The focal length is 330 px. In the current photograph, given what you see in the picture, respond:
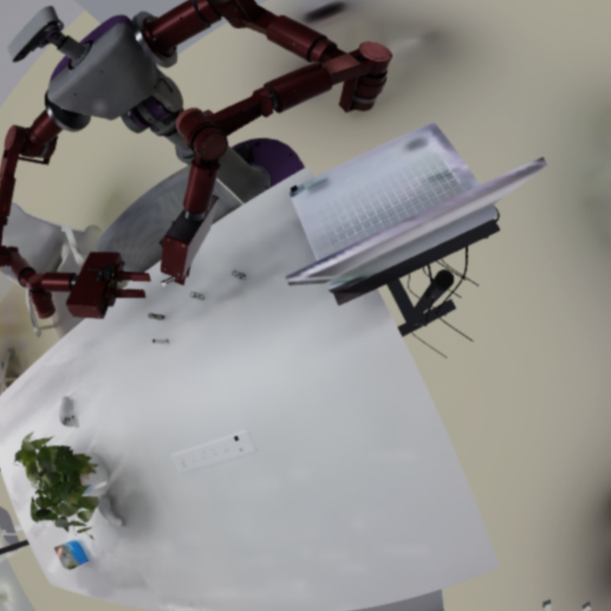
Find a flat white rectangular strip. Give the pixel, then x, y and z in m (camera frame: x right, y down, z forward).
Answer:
(206, 453), at (-0.279, 0.420, 0.848)

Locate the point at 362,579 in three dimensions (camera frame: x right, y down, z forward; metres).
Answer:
(0.158, 0.746, 0.678)

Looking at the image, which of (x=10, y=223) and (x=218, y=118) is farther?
(x=10, y=223)

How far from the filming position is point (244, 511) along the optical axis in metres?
0.799

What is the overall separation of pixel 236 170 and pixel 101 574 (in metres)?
1.896

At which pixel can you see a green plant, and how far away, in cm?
(65, 470), 73.6 cm

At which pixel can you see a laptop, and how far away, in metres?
[351,207], 0.653 metres

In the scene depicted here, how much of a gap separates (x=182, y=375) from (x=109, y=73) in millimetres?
829

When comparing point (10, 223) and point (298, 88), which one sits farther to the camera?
point (10, 223)

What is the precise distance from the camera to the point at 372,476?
2.349ft

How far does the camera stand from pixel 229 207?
0.919 m

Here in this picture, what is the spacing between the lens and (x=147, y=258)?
98.5cm

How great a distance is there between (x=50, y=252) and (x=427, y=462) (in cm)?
197.3

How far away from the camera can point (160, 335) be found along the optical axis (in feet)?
3.088

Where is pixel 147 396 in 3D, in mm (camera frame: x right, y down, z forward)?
(-496, 289, 934)

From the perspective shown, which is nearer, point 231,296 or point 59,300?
point 231,296

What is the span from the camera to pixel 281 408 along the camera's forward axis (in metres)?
0.803

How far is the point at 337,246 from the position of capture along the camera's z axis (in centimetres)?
65.0

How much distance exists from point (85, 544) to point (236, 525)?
3.055 feet

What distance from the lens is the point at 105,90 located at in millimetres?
585
